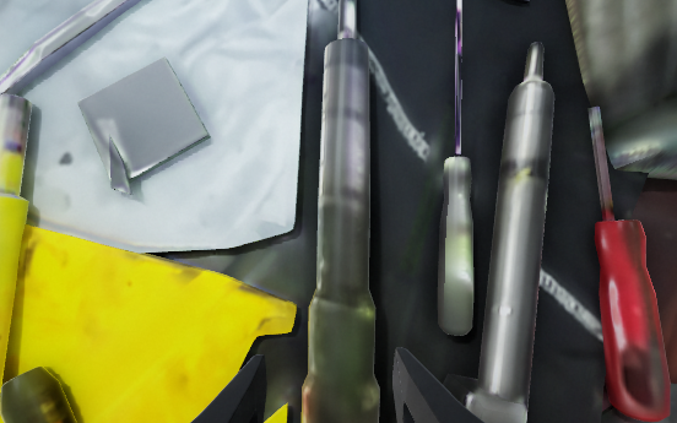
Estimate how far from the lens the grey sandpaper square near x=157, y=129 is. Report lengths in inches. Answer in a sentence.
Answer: The distance between the lens and the grey sandpaper square near x=157, y=129 is 5.6 inches.
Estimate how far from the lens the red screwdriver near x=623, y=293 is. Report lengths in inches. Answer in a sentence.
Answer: The camera is separated from the red screwdriver near x=623, y=293 by 5.5 inches.
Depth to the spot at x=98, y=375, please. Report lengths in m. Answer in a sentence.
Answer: The spot at x=98, y=375 sits 0.135 metres from the camera.
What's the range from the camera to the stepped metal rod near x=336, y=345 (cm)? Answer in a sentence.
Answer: Looking through the camera, the stepped metal rod near x=336, y=345 is about 12.3 centimetres away.
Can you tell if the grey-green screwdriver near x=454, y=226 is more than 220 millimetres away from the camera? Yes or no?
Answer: No
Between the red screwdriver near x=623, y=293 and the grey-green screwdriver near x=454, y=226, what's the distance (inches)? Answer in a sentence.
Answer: From the red screwdriver near x=623, y=293 to the grey-green screwdriver near x=454, y=226 it is 2.8 inches.
